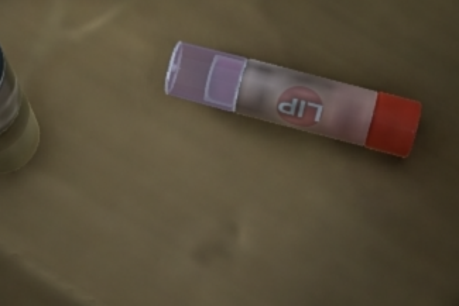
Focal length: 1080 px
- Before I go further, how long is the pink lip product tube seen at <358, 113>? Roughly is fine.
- 2 inches
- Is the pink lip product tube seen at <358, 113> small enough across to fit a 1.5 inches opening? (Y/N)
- Y
